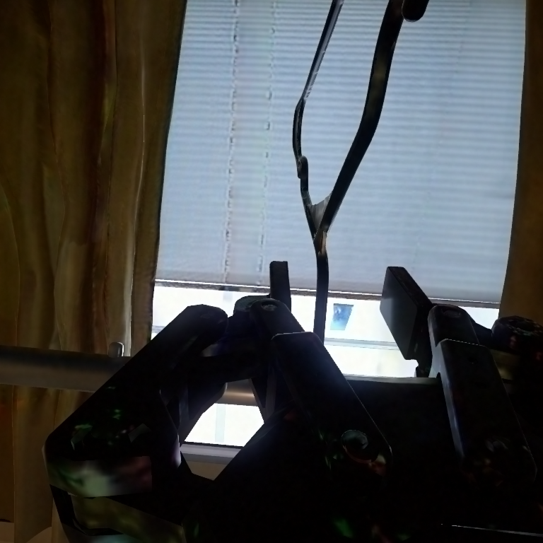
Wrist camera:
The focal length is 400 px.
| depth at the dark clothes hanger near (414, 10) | 10.2 cm. |
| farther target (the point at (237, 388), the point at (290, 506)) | The point at (237, 388). |
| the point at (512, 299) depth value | 100.1 cm. |
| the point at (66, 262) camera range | 90.7 cm. |
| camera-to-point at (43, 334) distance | 98.6 cm. |
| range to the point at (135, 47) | 90.5 cm. |
